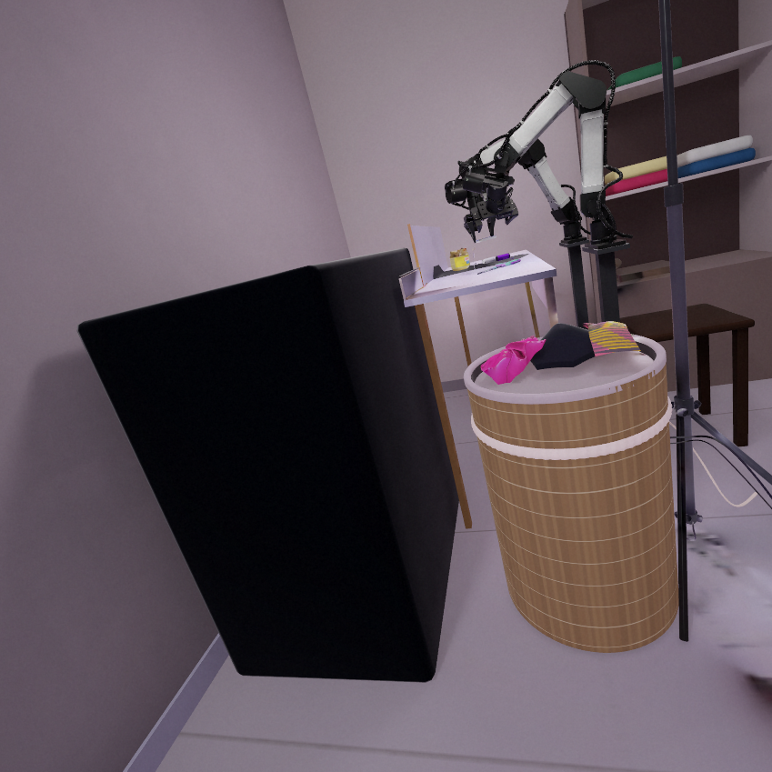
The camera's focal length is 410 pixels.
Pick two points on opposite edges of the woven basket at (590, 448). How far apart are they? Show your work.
Actual span ≈ 35.8 cm
Edges: (491, 506), (672, 488)
Span in pixels = √((672 - 491)² + (506 - 488)²) = 182 px
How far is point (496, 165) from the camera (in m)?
1.16
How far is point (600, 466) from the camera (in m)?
0.72
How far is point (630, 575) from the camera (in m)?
0.79
